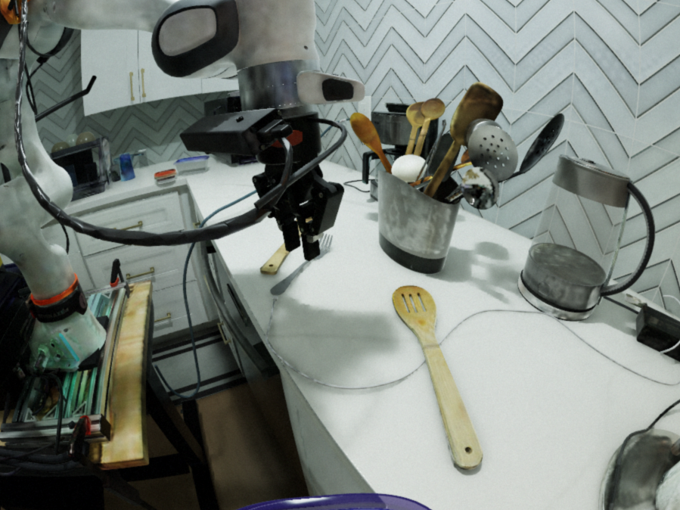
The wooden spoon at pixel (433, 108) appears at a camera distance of 23.1 inches.
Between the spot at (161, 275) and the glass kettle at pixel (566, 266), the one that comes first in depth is the glass kettle at pixel (566, 266).
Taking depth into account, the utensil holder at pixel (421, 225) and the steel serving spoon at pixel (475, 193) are 4.0 inches apart.
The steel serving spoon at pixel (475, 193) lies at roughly 16.4 inches from the camera.
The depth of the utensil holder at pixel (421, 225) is 18.8 inches.
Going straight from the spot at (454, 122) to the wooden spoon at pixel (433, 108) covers 7.2 inches.
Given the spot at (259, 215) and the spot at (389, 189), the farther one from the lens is the spot at (389, 189).
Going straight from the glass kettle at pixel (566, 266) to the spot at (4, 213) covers 34.3 inches.
